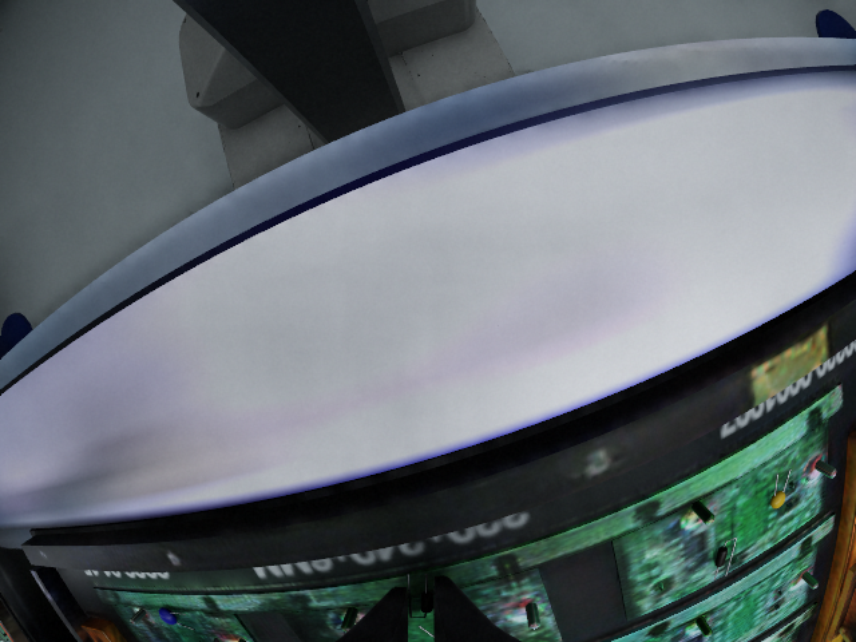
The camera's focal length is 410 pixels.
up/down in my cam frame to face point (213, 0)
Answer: up
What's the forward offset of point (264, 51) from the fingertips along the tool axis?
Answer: approx. 19.6 cm
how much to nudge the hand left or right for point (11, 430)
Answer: 14.3 cm left
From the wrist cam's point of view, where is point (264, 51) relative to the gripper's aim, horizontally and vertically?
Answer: 13.6 cm left / 29.0 cm up
